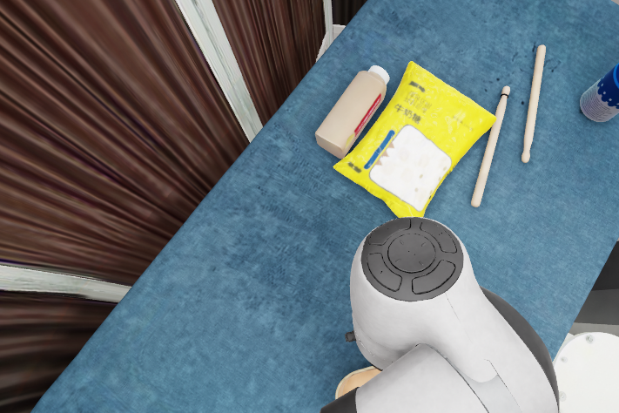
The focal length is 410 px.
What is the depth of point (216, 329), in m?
0.624
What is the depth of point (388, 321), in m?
0.278
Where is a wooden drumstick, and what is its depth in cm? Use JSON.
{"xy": [487, 162], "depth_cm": 69.6}
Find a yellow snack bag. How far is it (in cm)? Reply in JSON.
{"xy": [416, 125], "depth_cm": 66.7}
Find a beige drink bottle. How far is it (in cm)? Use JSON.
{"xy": [330, 131], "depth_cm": 65.2}
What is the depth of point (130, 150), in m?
0.715
